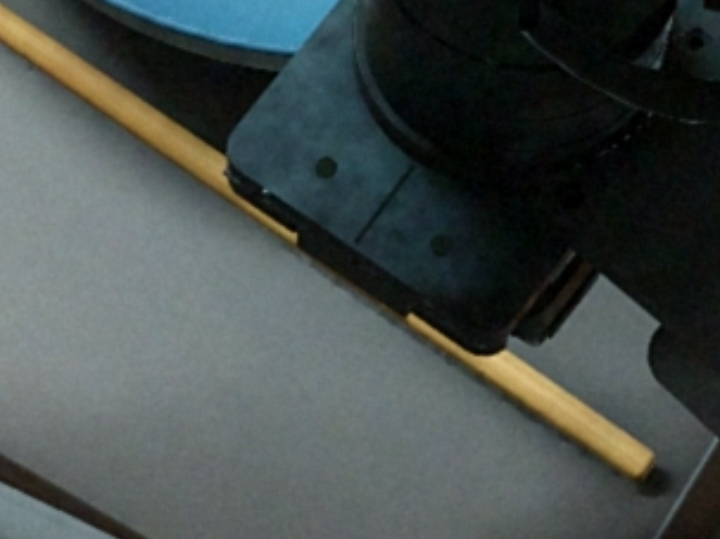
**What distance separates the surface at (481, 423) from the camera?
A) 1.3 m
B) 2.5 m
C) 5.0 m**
A

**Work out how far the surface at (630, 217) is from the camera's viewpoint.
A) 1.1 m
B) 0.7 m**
A

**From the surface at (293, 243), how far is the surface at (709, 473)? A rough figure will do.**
0.1 m.

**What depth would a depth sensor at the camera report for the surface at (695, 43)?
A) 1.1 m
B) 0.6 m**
A

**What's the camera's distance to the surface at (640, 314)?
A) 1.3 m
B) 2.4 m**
A

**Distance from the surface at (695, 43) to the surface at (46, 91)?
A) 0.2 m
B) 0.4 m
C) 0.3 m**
A

